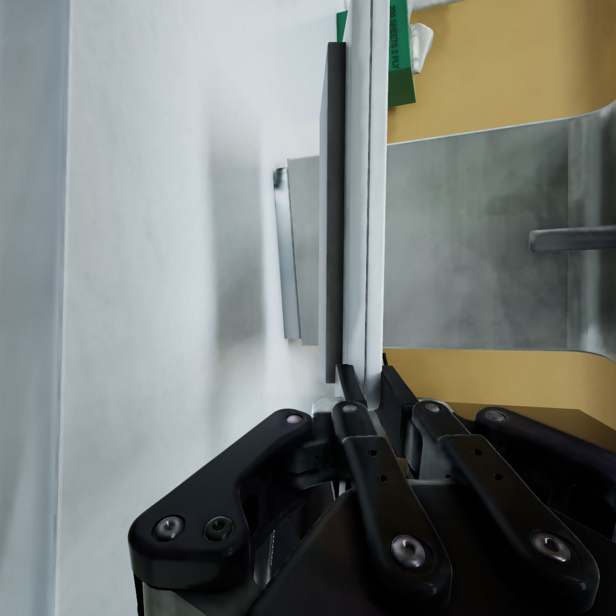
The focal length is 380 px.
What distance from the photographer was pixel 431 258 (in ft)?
1.035

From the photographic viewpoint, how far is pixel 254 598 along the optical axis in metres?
0.069

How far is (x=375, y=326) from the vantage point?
156 mm

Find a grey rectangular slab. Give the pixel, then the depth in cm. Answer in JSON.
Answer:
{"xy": [351, 90], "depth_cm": 15.2}

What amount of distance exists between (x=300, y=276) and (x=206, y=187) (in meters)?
0.132

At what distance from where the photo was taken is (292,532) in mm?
261

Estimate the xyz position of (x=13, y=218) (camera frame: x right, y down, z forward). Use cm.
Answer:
(-12.3, -3.7, 15.7)

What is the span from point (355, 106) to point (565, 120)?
0.706 ft

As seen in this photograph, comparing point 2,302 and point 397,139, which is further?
point 397,139

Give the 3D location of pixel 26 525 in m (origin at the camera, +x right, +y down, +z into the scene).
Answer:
(-0.110, 0.085, 0.148)

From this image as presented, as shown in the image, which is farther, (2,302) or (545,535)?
(2,302)

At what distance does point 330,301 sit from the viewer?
17.3cm

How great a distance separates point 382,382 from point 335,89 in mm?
128

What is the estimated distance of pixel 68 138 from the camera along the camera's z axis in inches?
5.96

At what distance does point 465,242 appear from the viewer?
306 mm

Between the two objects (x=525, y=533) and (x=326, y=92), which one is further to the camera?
(x=326, y=92)

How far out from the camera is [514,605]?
0.205 ft

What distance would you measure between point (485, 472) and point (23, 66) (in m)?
0.225
